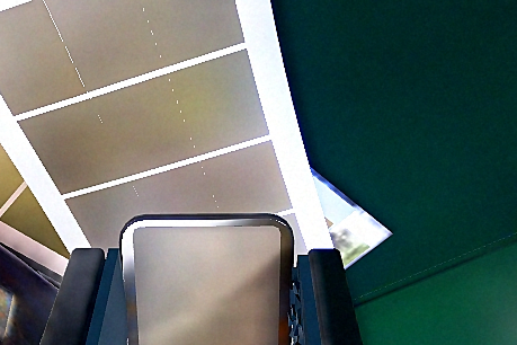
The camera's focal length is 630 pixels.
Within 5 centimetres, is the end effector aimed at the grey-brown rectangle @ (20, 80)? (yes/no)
no
